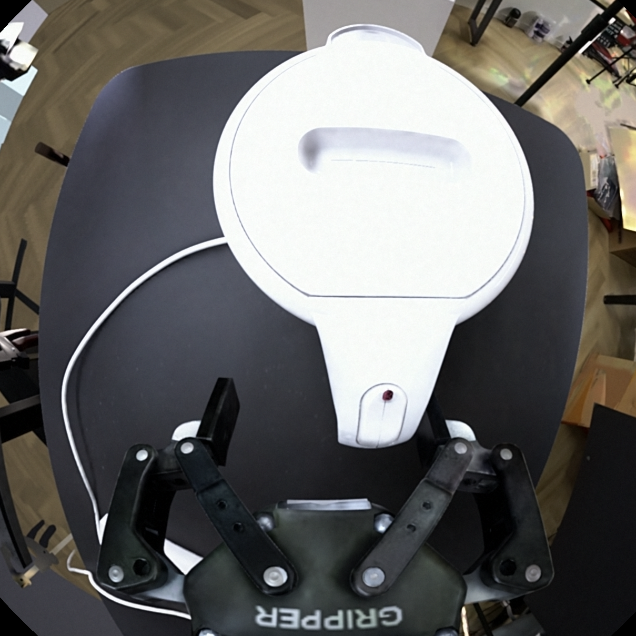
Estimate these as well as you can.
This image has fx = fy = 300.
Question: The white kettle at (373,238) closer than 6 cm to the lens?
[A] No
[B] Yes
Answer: [A]

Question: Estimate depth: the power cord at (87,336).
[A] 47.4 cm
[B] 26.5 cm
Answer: [B]

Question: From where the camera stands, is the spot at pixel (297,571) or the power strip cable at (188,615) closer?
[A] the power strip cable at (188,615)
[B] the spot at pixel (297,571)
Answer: [B]

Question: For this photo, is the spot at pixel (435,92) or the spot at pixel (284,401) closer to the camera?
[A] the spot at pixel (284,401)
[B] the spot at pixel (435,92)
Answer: [B]

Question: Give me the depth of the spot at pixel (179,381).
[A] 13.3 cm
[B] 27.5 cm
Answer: [B]

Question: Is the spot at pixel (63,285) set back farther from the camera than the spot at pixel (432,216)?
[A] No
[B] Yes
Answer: [B]

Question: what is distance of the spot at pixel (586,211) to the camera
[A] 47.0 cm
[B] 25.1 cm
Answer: [B]

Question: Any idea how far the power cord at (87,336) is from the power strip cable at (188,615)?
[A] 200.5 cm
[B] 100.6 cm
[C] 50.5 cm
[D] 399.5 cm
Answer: [C]

